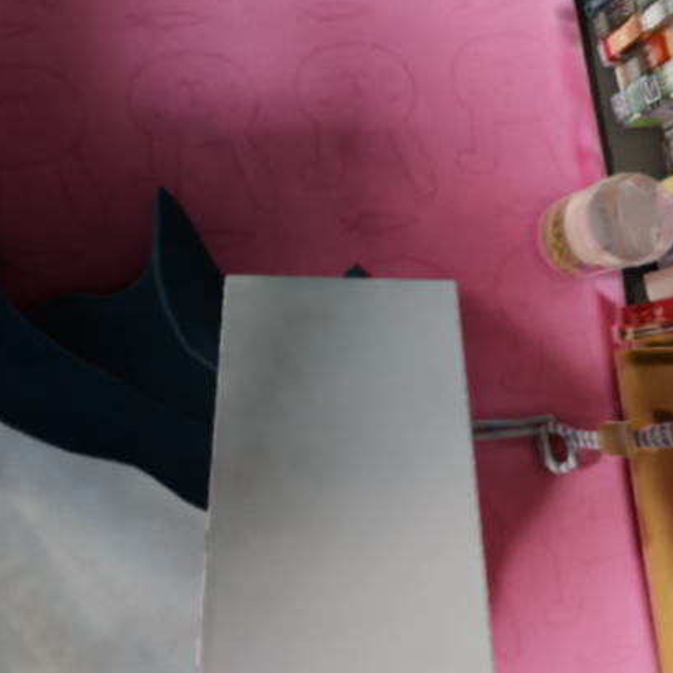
A string stretched from the clear plastic jar located at (591, 222) to the point at (553, 451) would measure 5.5 inches.
In the comparison between the point at (616, 147) and the point at (180, 614), the closer to the camera is the point at (180, 614).
Looking through the camera, the clear plastic jar located at (591, 222) is about 18.5 inches away.
